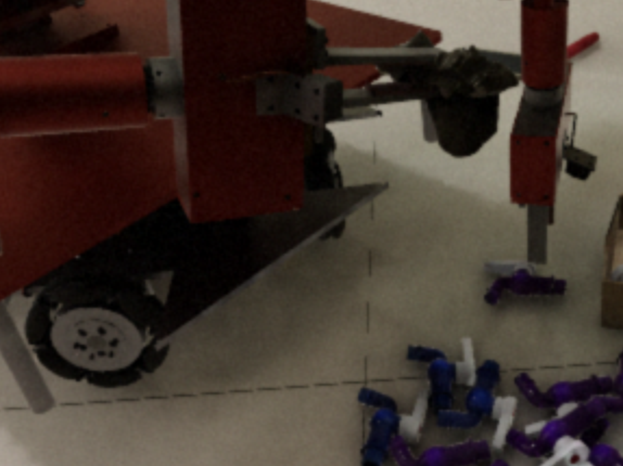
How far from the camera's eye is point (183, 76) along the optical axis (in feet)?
1.56

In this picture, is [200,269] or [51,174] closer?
[51,174]

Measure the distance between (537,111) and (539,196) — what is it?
0.268 ft

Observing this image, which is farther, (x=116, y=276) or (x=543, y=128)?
(x=116, y=276)

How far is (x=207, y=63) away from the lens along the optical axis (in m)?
0.48

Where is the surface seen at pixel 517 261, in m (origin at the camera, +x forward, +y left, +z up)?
(0.940, -0.244, -0.034)

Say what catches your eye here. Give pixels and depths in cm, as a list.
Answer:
- purple tap (524, 280): 90.3 cm
- blue tap (482, 406): 77.6 cm
- dark cloth rag (472, 74): 52.3 cm

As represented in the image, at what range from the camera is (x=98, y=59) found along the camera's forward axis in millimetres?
471

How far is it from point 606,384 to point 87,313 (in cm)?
51.9

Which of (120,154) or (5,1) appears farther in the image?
(5,1)

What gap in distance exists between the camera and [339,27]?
0.96 metres

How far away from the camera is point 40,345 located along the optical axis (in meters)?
0.87

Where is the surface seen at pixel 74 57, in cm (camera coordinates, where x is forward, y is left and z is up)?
(47.0, 13.0, 9.8)

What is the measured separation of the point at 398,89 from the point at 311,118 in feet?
0.27

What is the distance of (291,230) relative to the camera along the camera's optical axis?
0.88 m

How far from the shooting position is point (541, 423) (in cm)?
75.0

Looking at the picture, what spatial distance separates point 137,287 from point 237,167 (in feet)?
1.21

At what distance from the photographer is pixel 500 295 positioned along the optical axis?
905 millimetres
